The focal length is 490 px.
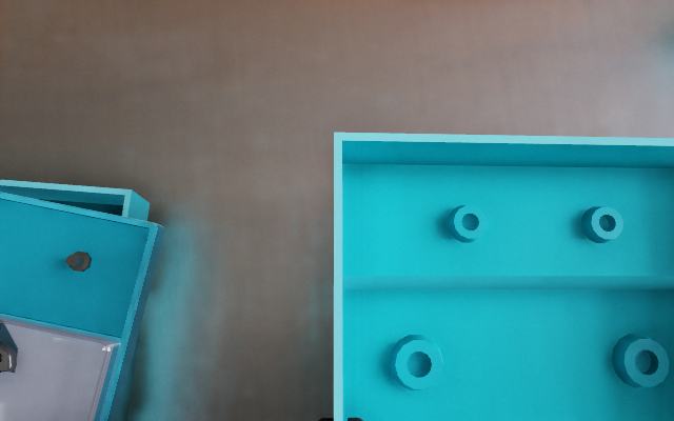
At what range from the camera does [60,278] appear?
134 mm

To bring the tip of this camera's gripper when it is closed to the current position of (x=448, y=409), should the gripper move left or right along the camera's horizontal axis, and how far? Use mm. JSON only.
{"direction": "right", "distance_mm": 25}

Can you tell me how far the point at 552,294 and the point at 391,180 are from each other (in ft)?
0.160

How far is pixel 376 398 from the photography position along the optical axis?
0.113 m

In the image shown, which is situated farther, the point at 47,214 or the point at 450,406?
the point at 47,214

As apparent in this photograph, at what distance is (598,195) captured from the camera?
0.116m

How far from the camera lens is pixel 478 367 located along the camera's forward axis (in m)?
0.115

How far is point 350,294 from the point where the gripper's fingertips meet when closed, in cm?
3.2

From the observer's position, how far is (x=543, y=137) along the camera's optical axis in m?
0.101

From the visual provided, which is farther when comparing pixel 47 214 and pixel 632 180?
pixel 47 214

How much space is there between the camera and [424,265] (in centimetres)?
11.1

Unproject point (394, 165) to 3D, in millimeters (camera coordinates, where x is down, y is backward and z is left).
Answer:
(-11, -115, -13)

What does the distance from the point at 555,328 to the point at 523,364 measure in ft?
0.038

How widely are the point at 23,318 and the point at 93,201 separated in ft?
0.131

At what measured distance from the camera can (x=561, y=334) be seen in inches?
4.63

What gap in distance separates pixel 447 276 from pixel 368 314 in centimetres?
2.1

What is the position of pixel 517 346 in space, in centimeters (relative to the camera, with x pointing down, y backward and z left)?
(3.3, -11.7, -4.3)

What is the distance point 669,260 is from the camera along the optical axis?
115 mm

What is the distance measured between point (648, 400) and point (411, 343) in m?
0.059

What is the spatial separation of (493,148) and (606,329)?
55 millimetres

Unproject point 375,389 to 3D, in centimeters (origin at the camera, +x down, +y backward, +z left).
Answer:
(4.2, -11.3, -0.9)

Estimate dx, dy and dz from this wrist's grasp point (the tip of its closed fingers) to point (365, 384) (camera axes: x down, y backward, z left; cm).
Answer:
(-0.8, -1.1, -0.6)

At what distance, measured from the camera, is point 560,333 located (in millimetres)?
118
